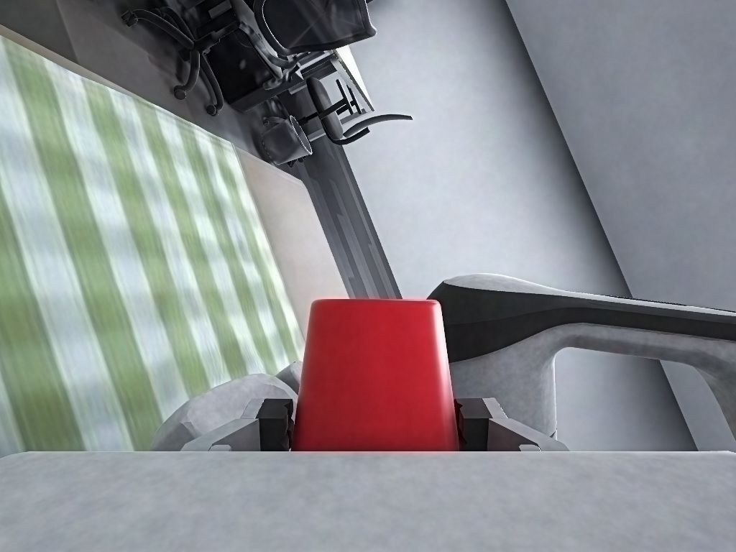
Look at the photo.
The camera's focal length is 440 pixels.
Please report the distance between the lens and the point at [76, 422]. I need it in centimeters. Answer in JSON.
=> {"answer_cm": 27.1}
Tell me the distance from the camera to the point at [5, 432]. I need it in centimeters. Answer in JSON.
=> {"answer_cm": 23.3}
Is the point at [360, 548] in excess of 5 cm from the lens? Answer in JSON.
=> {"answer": true}
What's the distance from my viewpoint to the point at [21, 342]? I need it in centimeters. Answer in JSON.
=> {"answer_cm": 25.8}
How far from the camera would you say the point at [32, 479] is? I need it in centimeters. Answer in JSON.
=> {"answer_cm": 9.9}
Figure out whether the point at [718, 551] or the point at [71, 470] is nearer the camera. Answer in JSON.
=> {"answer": "point at [718, 551]"}
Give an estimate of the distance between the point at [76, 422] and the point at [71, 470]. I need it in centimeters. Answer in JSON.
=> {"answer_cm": 20.6}
